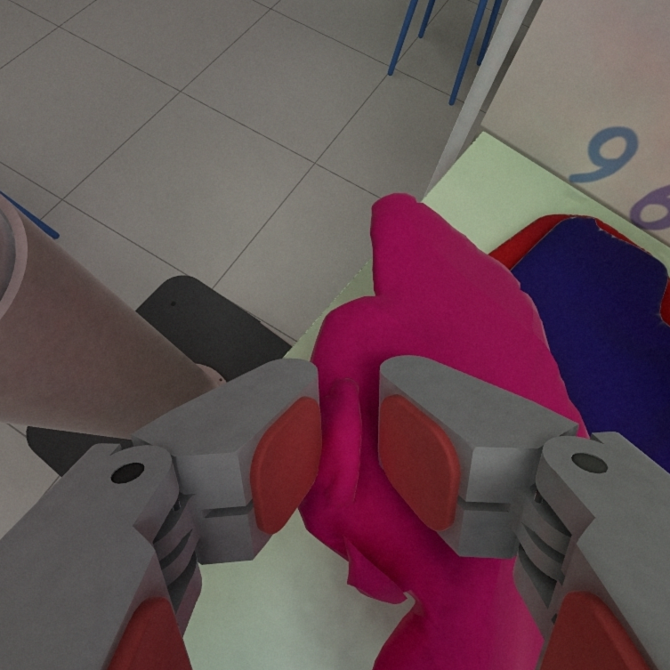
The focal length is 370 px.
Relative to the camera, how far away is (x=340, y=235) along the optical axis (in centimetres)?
123.9

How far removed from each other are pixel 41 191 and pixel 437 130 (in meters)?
1.411

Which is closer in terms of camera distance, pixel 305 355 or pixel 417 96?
pixel 305 355

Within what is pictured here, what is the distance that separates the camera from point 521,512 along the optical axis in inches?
3.24

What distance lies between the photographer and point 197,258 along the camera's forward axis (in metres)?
1.174

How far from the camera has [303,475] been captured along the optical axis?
0.105 metres

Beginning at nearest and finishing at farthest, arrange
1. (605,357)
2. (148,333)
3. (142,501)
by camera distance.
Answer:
(142,501)
(605,357)
(148,333)

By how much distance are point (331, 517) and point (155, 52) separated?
191.9 cm

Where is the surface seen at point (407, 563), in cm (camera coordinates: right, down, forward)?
(2.3, 7.2, 11.7)

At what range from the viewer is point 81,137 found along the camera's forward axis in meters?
1.298

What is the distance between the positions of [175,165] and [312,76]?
2.177ft

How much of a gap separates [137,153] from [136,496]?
1.540 m

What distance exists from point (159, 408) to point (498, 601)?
1.504 feet

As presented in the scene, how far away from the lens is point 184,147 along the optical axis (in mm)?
1315

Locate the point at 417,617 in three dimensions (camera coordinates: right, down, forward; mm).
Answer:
(27, 94, 123)

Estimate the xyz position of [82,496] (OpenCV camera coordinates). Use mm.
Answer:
(-46, 29, 67)

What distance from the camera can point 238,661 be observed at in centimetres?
25.3

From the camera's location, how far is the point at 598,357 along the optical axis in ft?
1.030

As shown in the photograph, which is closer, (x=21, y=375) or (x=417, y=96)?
(x=21, y=375)

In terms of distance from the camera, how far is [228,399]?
0.098 m

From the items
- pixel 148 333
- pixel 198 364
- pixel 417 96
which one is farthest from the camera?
pixel 417 96

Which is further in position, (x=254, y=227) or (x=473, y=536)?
(x=254, y=227)

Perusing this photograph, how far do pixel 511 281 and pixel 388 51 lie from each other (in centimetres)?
173.5
